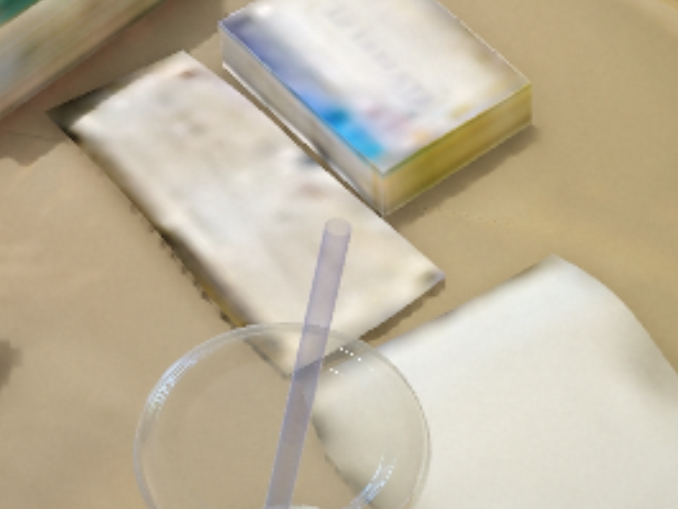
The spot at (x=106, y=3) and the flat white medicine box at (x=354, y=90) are 106mm apart.
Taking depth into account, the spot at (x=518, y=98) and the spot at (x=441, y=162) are 39mm apart.
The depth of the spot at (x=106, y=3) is 1201mm.
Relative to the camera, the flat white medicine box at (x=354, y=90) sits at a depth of 1171mm.
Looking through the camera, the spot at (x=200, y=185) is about 1167mm away.
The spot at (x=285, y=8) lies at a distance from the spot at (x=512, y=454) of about 214mm.
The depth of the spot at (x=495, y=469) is 1083mm.
